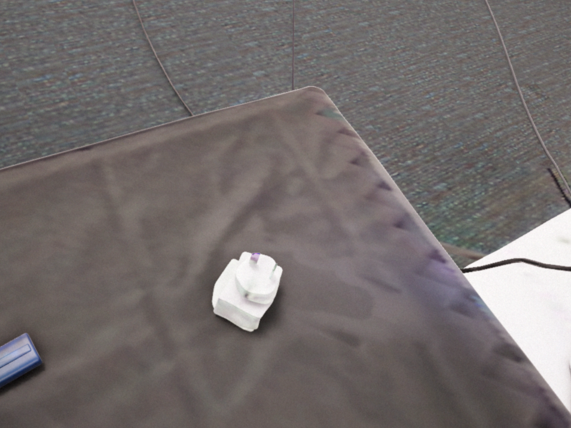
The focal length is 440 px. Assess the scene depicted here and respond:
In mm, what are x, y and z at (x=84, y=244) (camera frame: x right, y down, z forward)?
(-168, 26, 362)

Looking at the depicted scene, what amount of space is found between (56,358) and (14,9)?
52.81 inches

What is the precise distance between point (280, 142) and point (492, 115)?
1.245 m

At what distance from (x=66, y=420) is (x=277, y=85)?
1.171 meters

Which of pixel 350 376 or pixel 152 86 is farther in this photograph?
pixel 152 86

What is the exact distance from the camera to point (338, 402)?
1.111 ft

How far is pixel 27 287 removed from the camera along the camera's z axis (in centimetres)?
33.5

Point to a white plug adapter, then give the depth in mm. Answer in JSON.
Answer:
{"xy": [245, 306], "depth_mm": 336}

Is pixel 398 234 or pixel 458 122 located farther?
pixel 458 122

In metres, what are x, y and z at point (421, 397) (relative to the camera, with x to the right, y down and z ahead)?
(0.110, 0.148, 0.354)

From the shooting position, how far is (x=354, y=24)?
1579 millimetres

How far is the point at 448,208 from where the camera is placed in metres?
1.212

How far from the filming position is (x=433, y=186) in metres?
1.244

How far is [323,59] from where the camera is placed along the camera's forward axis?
4.717ft

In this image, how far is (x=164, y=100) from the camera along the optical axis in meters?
1.203

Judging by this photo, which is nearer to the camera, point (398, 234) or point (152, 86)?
point (398, 234)

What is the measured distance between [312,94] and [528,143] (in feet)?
3.909

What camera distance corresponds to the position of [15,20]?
1247 mm
